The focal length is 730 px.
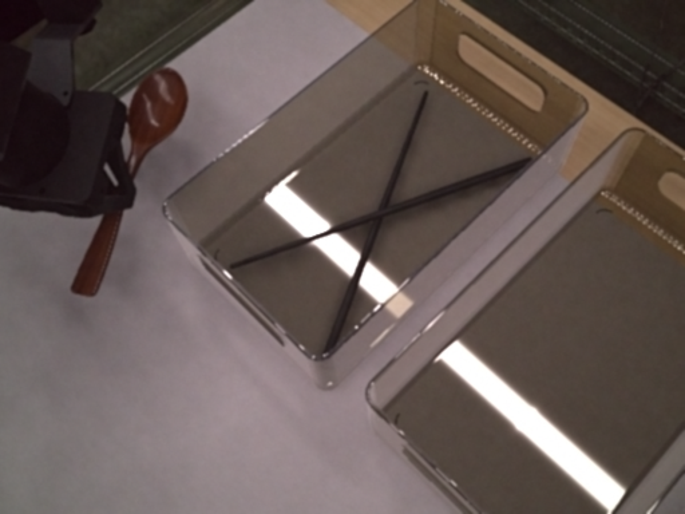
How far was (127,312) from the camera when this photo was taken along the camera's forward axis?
1.718ft

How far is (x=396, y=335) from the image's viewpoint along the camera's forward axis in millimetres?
507

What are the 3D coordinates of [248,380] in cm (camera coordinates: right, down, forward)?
(-6.4, 8.4, 49.8)

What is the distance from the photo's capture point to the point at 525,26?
143.2cm

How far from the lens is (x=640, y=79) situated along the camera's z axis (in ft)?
4.40

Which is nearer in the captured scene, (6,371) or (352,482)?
(352,482)

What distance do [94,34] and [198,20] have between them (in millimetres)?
221

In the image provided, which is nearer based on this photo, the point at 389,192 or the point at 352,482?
the point at 352,482

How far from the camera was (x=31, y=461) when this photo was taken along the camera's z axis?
0.48m

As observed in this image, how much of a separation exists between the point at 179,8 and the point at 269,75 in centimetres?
100.4

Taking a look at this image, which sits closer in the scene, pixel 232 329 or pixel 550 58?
pixel 232 329

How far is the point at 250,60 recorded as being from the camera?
2.029 ft

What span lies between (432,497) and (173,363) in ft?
0.64

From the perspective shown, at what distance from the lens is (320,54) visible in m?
0.62

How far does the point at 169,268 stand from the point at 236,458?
0.15m

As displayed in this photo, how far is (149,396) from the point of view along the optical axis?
1.627 ft

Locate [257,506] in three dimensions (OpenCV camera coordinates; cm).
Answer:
(-5.4, 15.7, 46.2)
